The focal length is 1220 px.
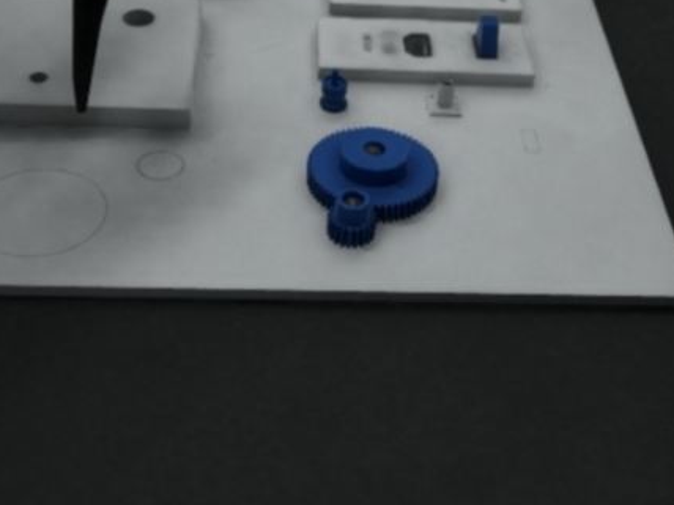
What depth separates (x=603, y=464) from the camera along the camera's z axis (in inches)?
18.71

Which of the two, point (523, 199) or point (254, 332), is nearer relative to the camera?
point (254, 332)

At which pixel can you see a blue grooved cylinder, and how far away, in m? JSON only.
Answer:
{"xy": [336, 103], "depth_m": 0.624}

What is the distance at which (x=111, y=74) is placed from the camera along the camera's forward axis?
617 millimetres

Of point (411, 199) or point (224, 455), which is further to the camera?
point (411, 199)

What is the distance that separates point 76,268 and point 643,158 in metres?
0.285

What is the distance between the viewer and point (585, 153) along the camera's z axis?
2.010 feet

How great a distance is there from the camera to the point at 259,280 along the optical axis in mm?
532

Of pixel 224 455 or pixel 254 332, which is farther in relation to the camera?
pixel 254 332

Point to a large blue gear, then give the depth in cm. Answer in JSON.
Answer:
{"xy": [392, 195], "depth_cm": 56.4}

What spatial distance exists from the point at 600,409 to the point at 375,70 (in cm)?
23.6

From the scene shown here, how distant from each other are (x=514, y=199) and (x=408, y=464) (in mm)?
166

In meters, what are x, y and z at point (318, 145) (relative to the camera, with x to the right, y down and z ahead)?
(-0.009, -0.052, 0.589)

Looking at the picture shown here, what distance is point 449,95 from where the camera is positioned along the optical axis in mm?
626

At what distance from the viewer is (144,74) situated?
24.35 inches

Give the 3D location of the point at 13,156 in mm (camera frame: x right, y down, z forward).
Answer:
(-154, -46, 586)

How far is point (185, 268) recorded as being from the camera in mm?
535

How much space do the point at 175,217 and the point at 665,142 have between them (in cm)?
26.2

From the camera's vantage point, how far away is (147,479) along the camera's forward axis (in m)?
0.460

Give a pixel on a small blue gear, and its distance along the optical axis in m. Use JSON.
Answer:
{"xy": [361, 232], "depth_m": 0.546}
